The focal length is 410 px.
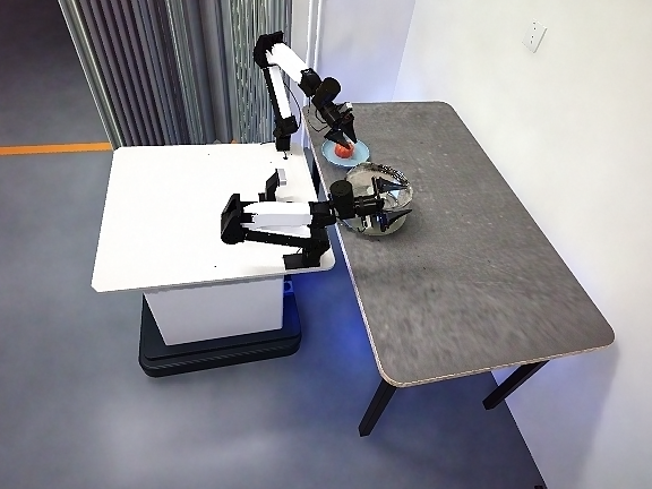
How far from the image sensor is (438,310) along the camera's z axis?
1.250 m

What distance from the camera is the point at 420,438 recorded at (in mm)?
1721

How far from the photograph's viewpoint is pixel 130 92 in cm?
237.7

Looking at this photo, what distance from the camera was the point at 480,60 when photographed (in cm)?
179.7

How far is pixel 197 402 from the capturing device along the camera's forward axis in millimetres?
1735

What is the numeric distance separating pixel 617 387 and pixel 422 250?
2.425ft

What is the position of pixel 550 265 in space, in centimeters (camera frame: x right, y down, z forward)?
(78.5, 7.3, 141.6)

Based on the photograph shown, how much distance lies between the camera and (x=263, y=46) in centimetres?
142.7

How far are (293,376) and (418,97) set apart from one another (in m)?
1.713

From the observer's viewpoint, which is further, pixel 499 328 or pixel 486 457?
pixel 486 457

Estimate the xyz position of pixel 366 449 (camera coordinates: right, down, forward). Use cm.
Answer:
(16.5, 84.1, 167.3)

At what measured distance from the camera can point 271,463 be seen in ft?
5.283

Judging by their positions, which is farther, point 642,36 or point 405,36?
point 405,36

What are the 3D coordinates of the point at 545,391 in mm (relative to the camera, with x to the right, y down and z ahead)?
(864, 579, 1600)

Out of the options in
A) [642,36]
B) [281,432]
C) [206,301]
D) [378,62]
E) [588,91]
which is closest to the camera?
[642,36]

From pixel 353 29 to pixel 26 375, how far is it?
93.56 inches

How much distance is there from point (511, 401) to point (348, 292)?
0.911 metres

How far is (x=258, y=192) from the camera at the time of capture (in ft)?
4.903

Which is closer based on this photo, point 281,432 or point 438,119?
point 281,432

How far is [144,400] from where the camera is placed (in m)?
1.722

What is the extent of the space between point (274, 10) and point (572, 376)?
2.213m

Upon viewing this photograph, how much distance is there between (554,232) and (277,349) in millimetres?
1199

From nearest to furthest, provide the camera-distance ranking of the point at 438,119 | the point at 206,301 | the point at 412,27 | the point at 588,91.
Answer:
the point at 588,91
the point at 206,301
the point at 438,119
the point at 412,27
